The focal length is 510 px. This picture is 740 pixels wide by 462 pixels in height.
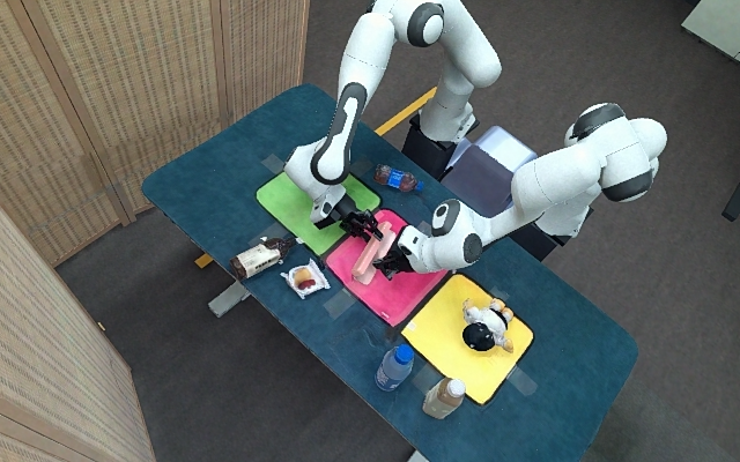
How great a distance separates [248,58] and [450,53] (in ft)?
2.98

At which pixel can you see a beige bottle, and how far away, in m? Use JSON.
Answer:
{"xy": [433, 407], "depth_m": 1.244}

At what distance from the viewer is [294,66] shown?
2348 millimetres

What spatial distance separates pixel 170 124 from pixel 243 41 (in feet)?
1.37

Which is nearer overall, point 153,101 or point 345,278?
point 345,278

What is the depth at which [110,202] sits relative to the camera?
2.08 meters

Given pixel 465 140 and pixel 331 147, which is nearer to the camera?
pixel 331 147

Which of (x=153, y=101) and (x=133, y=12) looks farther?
(x=153, y=101)

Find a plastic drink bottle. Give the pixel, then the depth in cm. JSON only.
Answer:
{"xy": [401, 183], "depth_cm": 161.0}

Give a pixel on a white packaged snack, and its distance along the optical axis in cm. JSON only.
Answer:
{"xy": [305, 283], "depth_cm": 139.0}

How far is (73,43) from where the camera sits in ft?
4.78

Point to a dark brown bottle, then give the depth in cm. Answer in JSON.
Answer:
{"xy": [258, 259], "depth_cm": 136.8}

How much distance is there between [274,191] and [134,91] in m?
0.64

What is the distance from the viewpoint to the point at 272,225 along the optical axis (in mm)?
1498

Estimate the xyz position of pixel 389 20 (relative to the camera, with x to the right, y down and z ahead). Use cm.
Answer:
(4.6, -50.9, 123.9)

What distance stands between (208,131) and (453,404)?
1.51 m

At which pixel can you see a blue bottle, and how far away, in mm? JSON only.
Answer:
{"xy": [387, 370], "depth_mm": 1197}

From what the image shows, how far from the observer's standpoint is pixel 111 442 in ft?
3.75

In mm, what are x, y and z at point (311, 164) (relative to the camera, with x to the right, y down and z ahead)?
(-146, -166, 1283)

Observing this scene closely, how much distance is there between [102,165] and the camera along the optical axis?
1.90 meters

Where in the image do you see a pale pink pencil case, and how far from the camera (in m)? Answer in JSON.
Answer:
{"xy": [365, 269], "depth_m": 1.464}

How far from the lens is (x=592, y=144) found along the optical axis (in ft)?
3.55

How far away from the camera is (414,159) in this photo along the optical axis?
1903mm
